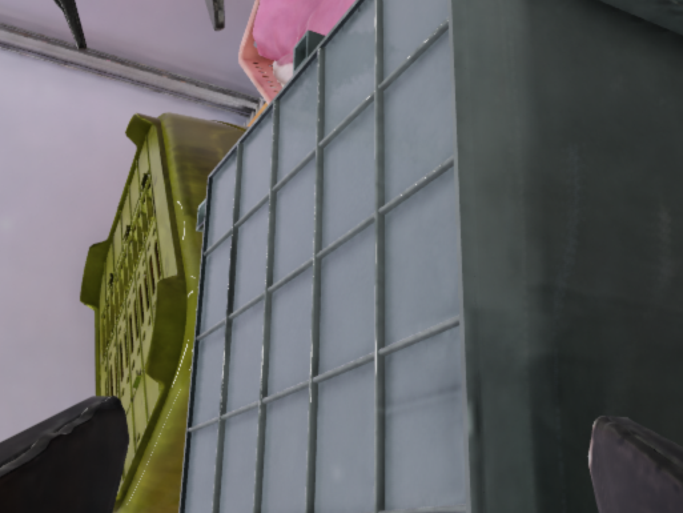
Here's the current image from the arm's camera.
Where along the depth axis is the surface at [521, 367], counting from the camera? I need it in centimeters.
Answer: 21.0 cm
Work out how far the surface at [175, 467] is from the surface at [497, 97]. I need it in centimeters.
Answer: 41.2 cm
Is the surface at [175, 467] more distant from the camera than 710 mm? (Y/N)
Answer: N
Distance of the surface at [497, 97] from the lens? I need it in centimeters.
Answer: 24.0 cm
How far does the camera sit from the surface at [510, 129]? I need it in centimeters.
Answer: 23.7 cm
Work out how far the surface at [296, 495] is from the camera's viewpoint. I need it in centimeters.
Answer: 29.6 cm
